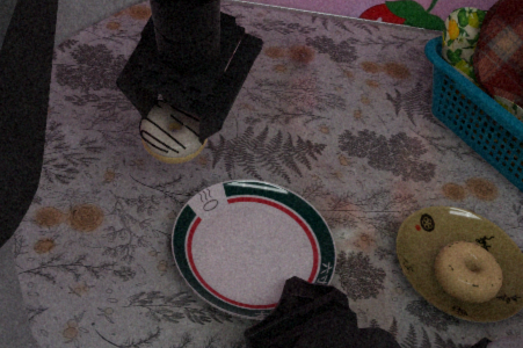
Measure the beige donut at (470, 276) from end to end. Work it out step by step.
Actual size ≈ 6.8 cm
Edge pixels: (447, 293), (489, 251)
Apparent size = √((489 − 447)² + (293 − 251)²) = 59 px
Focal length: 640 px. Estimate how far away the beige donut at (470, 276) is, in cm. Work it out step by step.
Depth = focal length × actual size / apparent size = 640 × 6.8 / 59 = 73.8 cm
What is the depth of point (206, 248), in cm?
70.3
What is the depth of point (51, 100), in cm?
84.7
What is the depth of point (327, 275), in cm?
68.2
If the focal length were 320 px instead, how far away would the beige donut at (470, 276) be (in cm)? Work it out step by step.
Depth = focal length × actual size / apparent size = 320 × 6.8 / 59 = 36.9 cm
